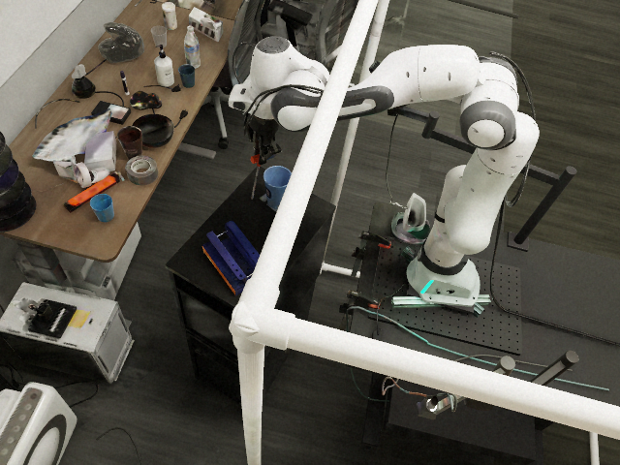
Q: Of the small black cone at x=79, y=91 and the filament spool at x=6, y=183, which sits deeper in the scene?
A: The small black cone.
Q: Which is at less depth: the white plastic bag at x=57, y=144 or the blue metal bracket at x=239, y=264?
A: The blue metal bracket.
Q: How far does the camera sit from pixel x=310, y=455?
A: Approximately 2.24 metres.
